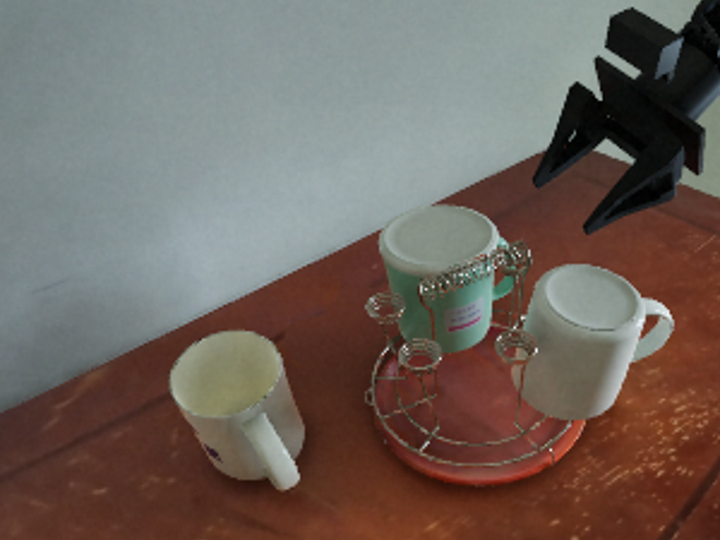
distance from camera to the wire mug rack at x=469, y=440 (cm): 45
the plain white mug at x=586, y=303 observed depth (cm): 38
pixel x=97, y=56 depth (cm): 45
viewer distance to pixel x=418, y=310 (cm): 46
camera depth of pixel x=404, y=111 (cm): 66
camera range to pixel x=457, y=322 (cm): 47
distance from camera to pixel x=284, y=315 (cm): 61
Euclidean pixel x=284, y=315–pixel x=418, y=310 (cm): 20
